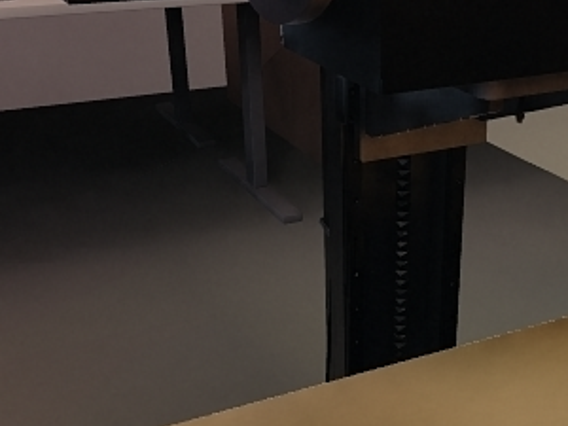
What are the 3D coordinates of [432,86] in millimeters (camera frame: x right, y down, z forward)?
(97, -82, 587)

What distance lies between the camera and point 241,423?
0.664 metres

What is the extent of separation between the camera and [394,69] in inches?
22.54

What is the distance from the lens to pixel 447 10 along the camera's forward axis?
57.3 centimetres

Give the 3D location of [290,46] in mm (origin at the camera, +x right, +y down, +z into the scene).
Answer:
(7, -125, 699)

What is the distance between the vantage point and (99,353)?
223.4 cm

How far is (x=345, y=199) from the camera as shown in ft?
2.923

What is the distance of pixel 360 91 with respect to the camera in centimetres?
81.4

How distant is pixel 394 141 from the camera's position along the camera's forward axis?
2.773 ft

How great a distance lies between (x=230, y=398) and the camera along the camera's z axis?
201.8 cm

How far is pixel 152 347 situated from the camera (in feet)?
7.376

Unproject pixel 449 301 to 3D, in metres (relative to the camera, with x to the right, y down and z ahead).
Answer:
(0.184, 0.098, 0.978)
